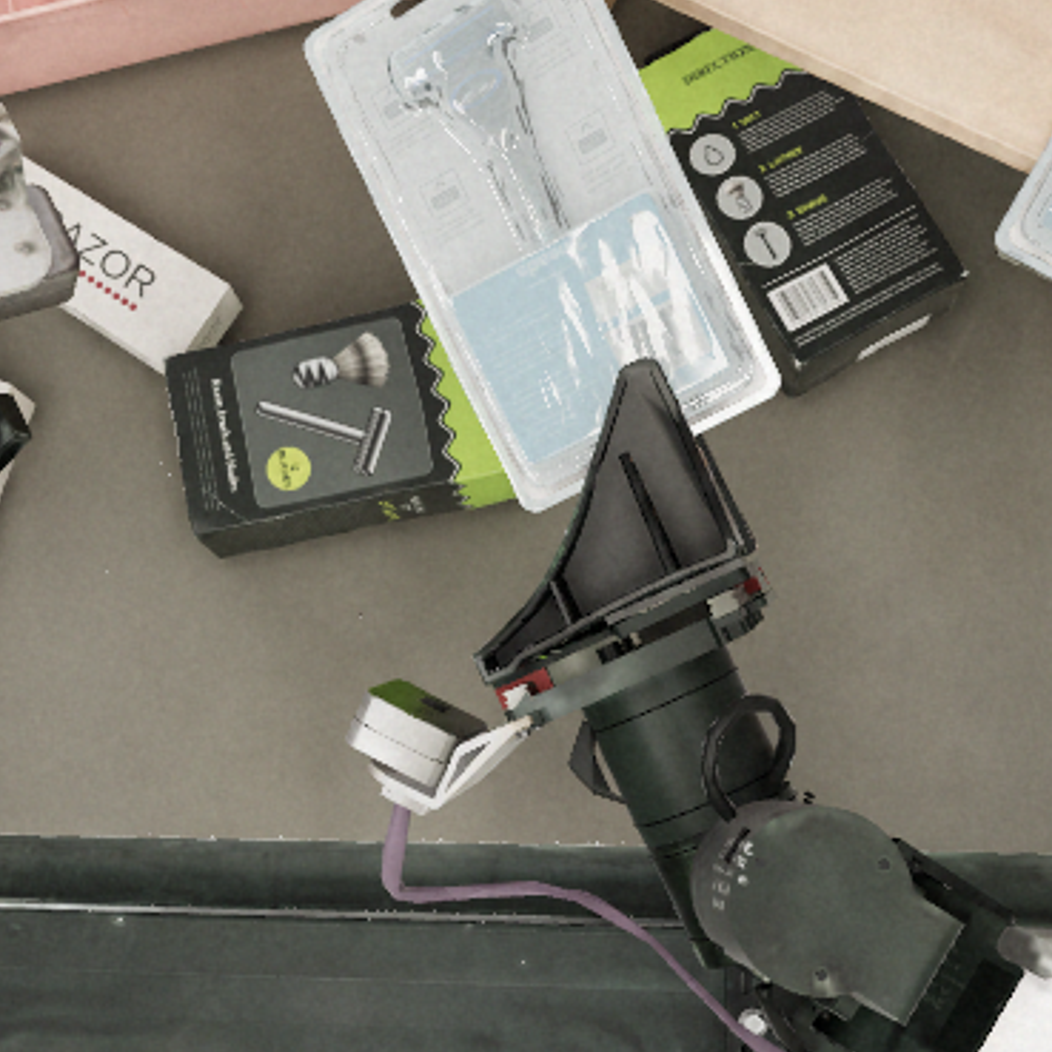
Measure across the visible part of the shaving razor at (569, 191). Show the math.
Actual span ≈ 10.6 cm
Edges: (408, 269), (669, 144)
Span in the image = √((669 − 408)² + (269 − 144)²) = 289 px
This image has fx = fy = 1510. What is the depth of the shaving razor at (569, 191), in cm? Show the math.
Depth = focal length × actual span / span in the image = 1510 × 10.6 / 289 = 55.4 cm
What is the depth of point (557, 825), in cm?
78.2
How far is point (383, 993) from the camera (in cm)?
77.4
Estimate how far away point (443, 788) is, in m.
0.541
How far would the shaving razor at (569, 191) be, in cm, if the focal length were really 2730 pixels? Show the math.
Depth = focal length × actual span / span in the image = 2730 × 10.6 / 289 = 100.1 cm
